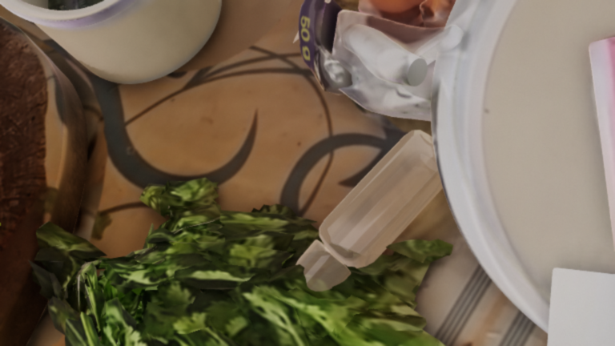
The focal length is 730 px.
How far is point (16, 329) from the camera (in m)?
0.467
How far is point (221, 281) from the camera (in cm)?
41.3
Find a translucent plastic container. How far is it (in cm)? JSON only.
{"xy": [407, 170], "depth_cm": 42.7}
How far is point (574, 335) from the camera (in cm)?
36.1
